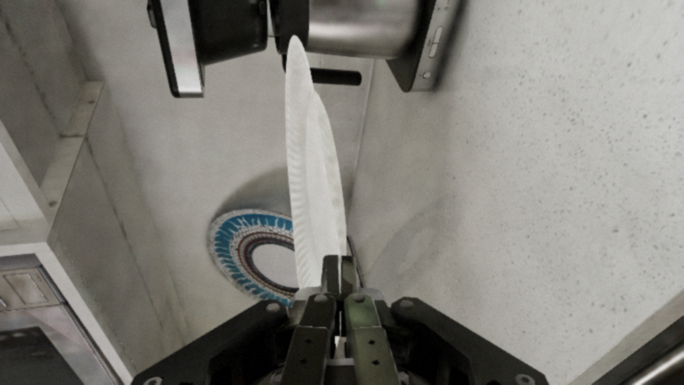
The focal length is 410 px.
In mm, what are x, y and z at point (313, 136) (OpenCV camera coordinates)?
(-21, -42, 310)

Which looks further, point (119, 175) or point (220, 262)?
point (220, 262)

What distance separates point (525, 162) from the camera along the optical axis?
0.397 metres

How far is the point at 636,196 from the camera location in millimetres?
287

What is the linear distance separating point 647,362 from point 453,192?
280 mm

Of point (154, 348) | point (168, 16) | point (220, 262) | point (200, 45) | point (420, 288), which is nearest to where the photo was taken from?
point (168, 16)

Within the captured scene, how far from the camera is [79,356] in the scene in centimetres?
68.7

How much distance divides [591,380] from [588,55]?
0.282 meters

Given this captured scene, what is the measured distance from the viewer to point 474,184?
490 mm

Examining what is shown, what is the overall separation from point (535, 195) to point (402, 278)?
0.405 meters

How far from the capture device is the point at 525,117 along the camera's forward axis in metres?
0.391

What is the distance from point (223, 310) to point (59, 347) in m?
0.717

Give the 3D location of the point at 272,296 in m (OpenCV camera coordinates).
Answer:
(-0.206, 0.305, 1.213)

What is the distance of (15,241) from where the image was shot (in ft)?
1.583

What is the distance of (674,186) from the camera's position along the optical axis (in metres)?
0.260

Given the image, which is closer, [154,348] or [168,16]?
[168,16]

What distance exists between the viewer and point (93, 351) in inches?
27.03
